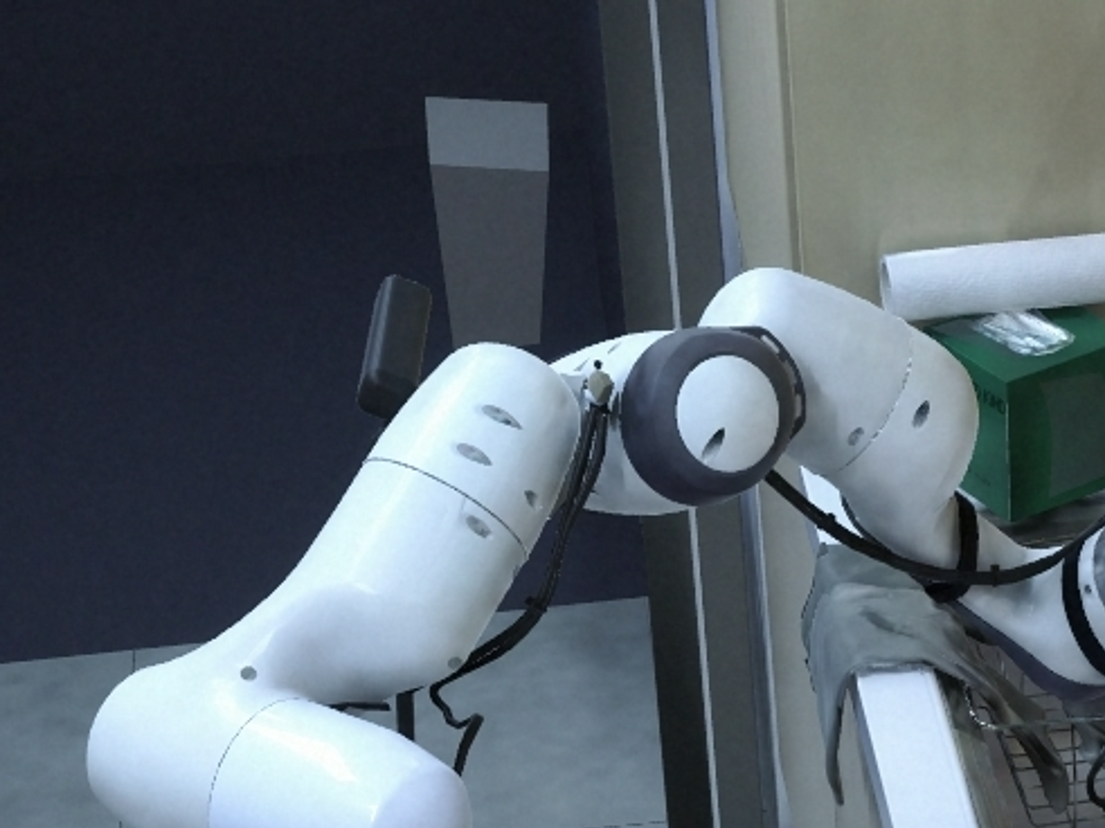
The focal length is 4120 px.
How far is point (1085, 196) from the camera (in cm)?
320.1
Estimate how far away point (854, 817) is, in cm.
327.4
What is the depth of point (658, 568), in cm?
410.0
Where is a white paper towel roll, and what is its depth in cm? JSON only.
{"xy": [995, 289], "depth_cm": 315.4}
